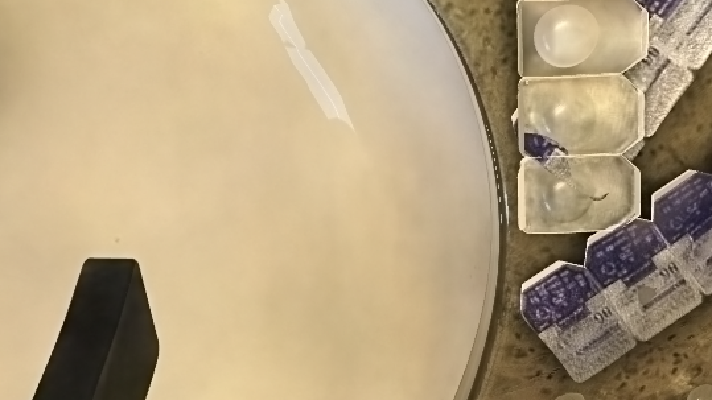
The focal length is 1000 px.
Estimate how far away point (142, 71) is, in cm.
48.4
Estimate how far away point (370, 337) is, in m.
0.474
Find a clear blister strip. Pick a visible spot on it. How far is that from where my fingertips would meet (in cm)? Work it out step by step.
Where the fingertips would meet: pixel (438, 242), depth ≈ 16.1 cm
Clear blister strip: pixel (576, 86), depth ≈ 35.4 cm
Ahead = object depth − fingertip depth = 35.4 − 16.1 = 19.3 cm
Right of the fingertips ≈ 5.2 cm
Down from the fingertips ≈ -4.6 cm
Distance = √(ahead² + right² + down²) = √(19.3² + 5.2² + (-4.6)²) = 20.5 cm
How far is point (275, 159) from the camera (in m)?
0.487
